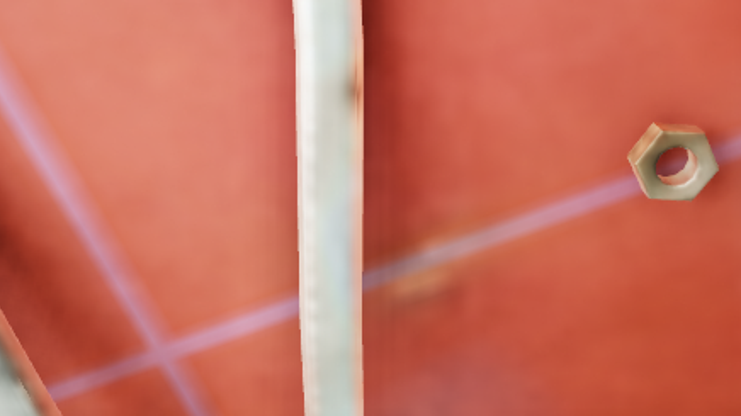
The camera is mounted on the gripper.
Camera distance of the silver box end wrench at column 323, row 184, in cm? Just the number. 10.3
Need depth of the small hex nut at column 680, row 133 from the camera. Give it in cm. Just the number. 10.7
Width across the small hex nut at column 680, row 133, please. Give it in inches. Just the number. 0.5
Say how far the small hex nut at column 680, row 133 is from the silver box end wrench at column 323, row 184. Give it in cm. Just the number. 5.1
